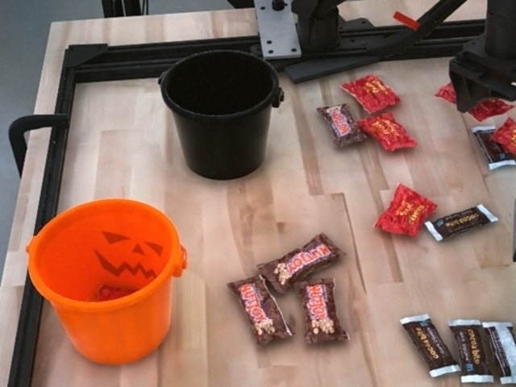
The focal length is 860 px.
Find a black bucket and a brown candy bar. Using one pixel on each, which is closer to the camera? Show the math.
Black bucket: at (220, 144), depth ≈ 106.0 cm
Brown candy bar: at (259, 309), depth ≈ 92.8 cm
Comparison: 92.8 < 106.0
Answer: brown candy bar
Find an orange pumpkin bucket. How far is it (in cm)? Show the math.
Pixel: (103, 243)
Edge pixels: (72, 207), (161, 341)
Apparent span = √((161 − 72)² + (341 − 207)²) = 161 px
True span ≈ 17.0 cm
Distance = focal length × true span ÷ apparent span = 860 × 17.0 ÷ 161 = 90.8 cm
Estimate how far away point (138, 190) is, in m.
1.103
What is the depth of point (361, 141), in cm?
116.2
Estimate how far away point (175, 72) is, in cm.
110.1
